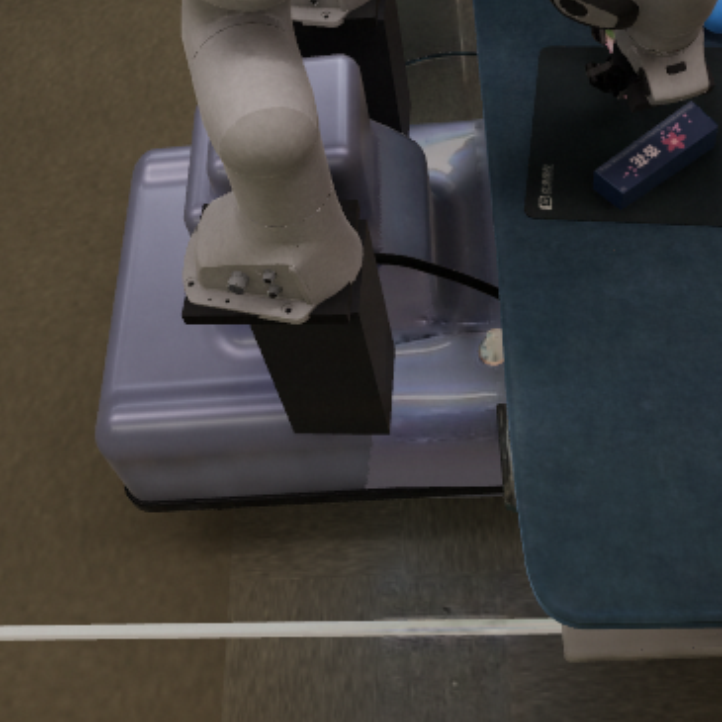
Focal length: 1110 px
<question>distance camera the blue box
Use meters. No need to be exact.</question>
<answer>Looks like 1.3 m.</answer>
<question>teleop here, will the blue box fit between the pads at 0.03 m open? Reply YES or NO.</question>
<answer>NO</answer>
